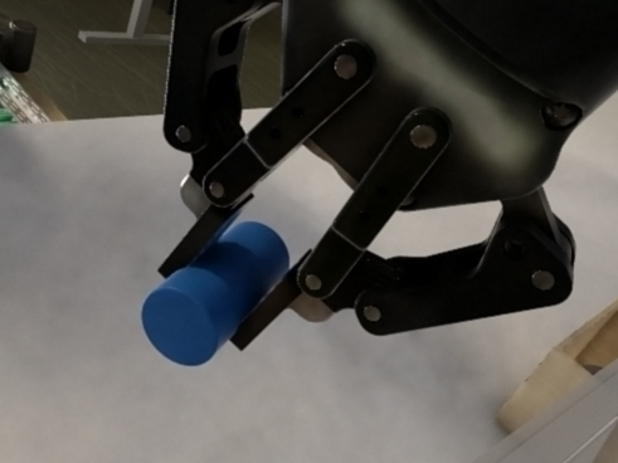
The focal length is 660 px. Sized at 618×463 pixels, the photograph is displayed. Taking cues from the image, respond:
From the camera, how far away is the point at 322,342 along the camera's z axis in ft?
1.350

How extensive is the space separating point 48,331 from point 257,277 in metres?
0.161

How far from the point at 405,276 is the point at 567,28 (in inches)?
3.77

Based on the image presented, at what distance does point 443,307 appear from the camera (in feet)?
0.602

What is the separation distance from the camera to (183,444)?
0.310 meters

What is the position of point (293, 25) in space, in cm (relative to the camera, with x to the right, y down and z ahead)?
(-0.4, -5.3, 17.0)

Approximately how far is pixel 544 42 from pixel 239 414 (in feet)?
0.850

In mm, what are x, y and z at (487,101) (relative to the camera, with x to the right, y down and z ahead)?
(42, -31, 160)

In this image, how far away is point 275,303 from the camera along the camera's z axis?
8.19 inches

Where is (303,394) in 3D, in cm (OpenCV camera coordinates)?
(-0.4, 9.0, 36.9)

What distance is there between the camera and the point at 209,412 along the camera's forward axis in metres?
0.332

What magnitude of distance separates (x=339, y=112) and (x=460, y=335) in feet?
1.101

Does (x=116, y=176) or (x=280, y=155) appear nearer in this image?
(x=280, y=155)

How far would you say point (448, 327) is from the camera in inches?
18.91

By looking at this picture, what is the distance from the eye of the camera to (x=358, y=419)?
1.212 feet

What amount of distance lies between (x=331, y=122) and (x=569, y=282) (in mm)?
72

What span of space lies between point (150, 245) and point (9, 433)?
0.166 m

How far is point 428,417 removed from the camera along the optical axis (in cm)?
39.4

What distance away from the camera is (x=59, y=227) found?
1.321ft
